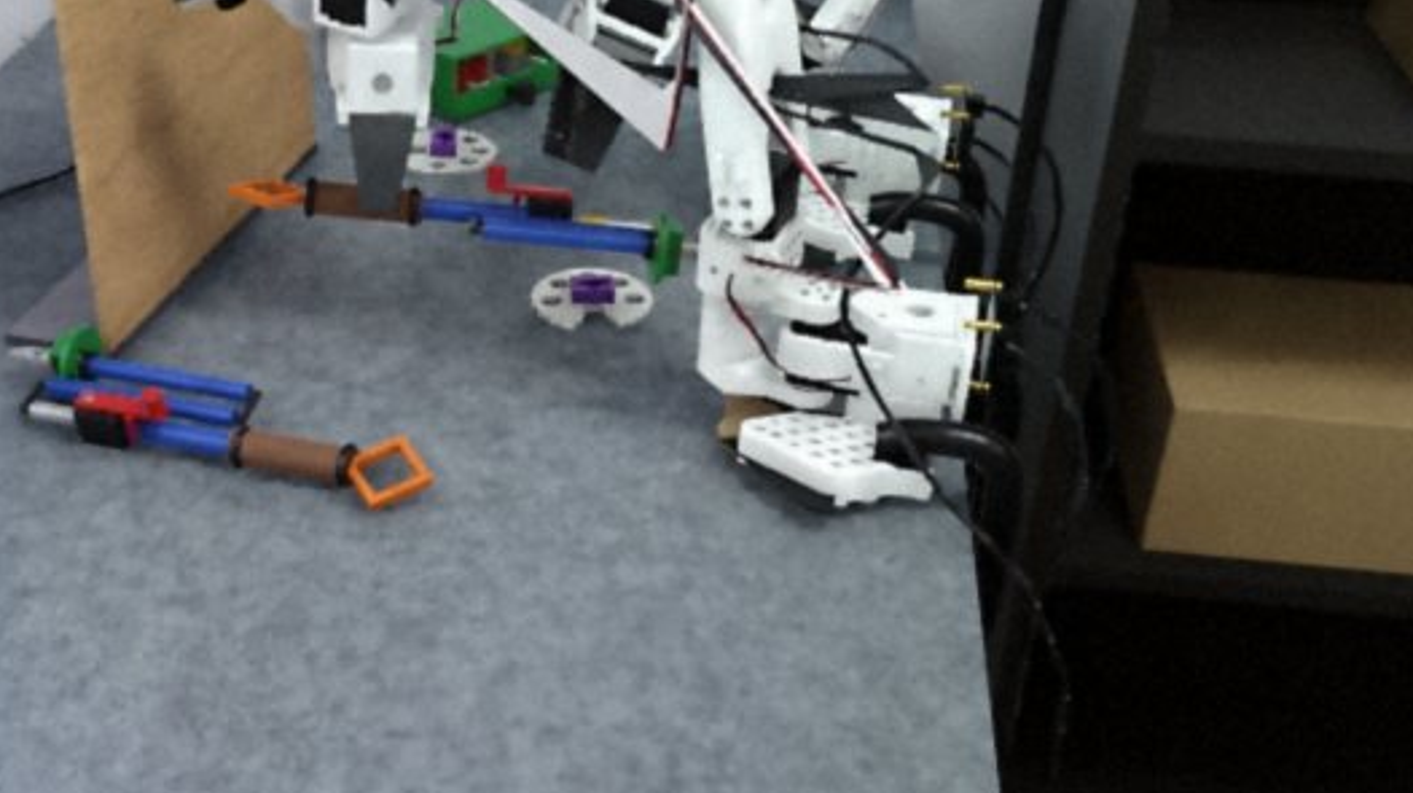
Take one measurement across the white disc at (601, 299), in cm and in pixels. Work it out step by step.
True span ~ 6.3 cm
Edge pixels: (532, 299), (652, 299)
Span in pixels = 652 - 532 = 120 px
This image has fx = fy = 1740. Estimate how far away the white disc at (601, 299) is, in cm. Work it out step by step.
Distance from the camera = focal length * true span / span in pixels = 1740 * 6.3 / 120 = 91.3 cm
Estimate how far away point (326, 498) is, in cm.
76.6
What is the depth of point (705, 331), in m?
0.783
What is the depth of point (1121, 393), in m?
1.413
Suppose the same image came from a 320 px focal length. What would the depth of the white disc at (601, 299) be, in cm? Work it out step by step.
Distance from the camera = focal length * true span / span in pixels = 320 * 6.3 / 120 = 16.8 cm
